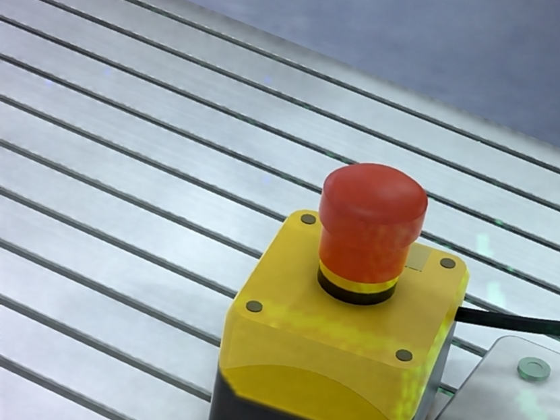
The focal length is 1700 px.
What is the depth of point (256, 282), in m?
0.612
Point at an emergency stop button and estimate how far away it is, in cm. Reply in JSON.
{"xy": [373, 352], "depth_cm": 59.1}
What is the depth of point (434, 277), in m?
0.632
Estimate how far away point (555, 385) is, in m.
0.656
